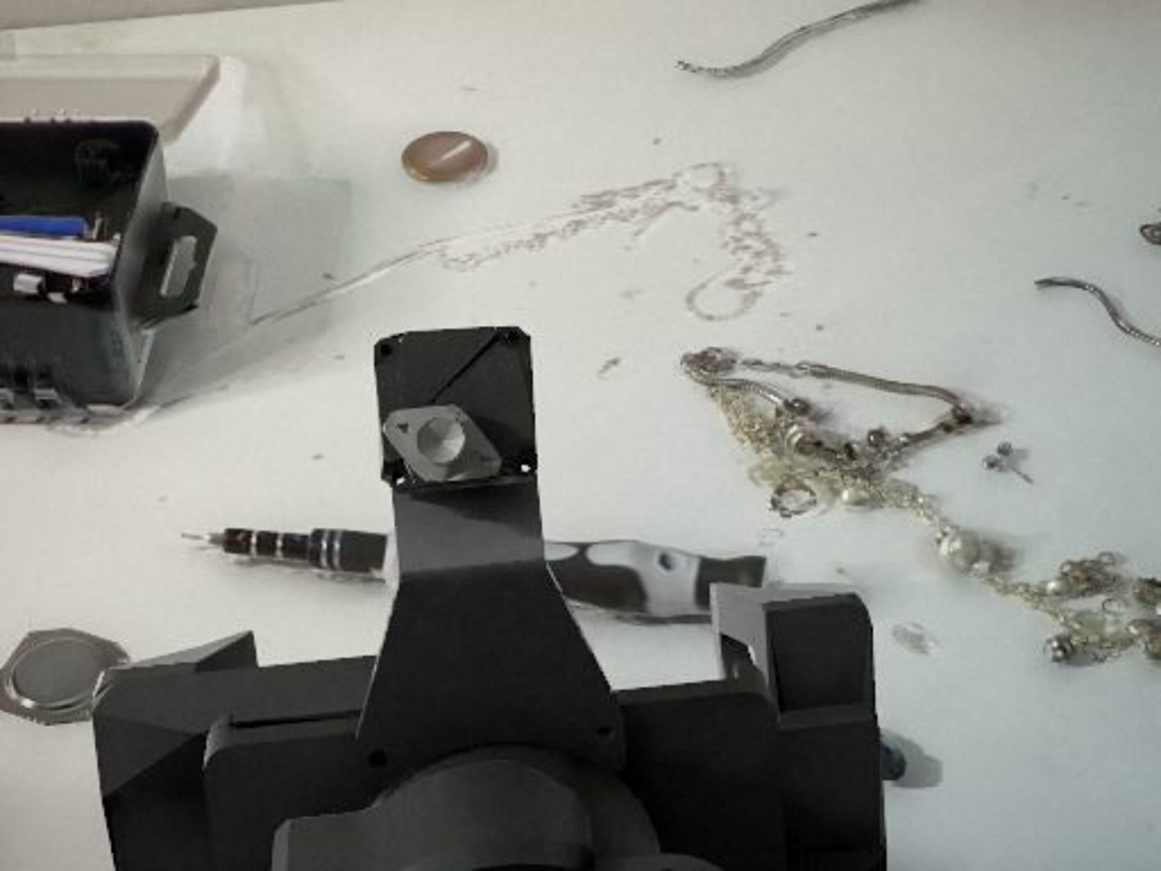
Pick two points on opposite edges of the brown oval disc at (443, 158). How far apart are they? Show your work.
Real size ≈ 2.8 cm
Edge pixels: (401, 158), (487, 158)
Size in pixels = 487 - 401 = 86 px
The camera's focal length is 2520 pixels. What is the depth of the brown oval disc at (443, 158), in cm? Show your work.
Distance from the camera = focal length · real size / size in pixels = 2520 · 2.8 / 86 = 82.0 cm
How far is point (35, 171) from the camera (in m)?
0.780
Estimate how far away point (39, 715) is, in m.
0.642
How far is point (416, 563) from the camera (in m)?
0.429
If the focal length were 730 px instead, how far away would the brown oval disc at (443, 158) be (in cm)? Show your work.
Distance from the camera = focal length · real size / size in pixels = 730 · 2.8 / 86 = 23.8 cm
